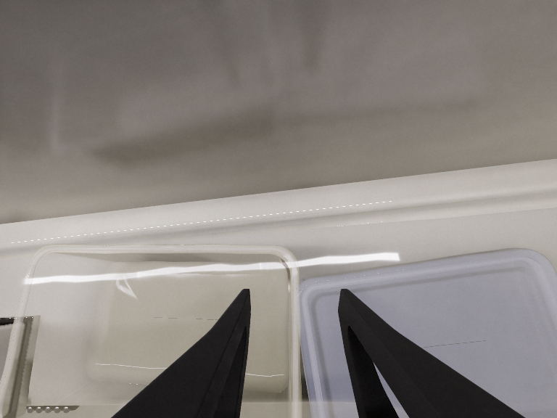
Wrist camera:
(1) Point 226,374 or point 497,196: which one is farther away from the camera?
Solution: point 497,196
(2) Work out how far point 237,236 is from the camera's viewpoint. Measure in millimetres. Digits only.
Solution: 155
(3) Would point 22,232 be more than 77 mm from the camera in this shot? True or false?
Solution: true
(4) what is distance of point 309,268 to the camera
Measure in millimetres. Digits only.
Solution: 146
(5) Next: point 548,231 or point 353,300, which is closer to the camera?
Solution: point 353,300
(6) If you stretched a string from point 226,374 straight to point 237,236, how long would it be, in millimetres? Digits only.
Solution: 95
